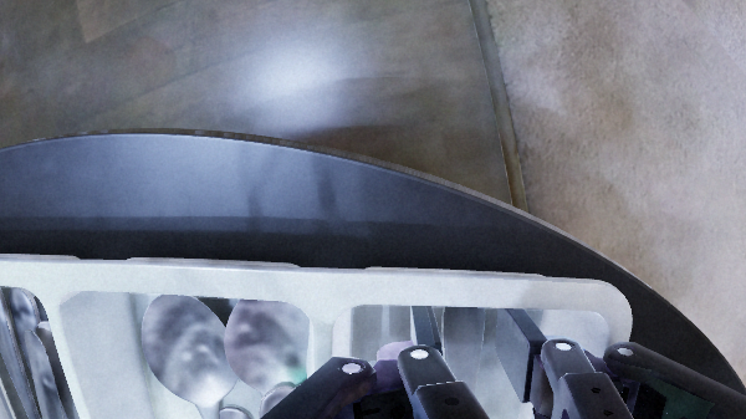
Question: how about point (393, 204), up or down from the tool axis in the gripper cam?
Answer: Up.

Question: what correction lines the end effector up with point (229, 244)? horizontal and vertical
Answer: Left by 8.6 cm / up by 2.8 cm.

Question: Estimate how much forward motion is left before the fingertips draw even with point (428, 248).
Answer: 1.4 cm.

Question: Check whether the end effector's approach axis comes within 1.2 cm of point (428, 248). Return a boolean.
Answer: False

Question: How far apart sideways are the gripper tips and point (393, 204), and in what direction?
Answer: Left by 2.5 cm.

